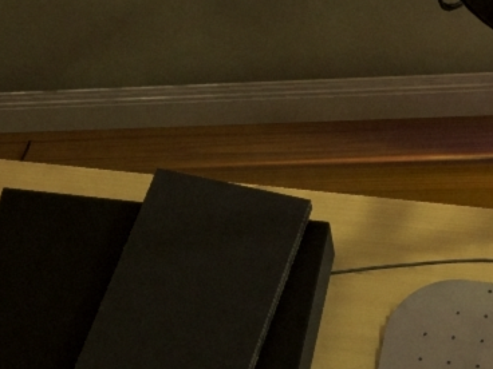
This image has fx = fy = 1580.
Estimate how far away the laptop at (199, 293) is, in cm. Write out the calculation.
Physical size ≈ 23.5 cm
Endpoints: (116, 263), (271, 320)
Size in the image = √((271 - 116)² + (320 - 263)²) = 165 px
Depth = focal length · physical size / size in the image = 1580 · 23.5 / 165 = 225.0 cm
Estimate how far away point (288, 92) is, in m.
3.290
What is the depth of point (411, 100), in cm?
327.5
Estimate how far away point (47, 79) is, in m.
3.337
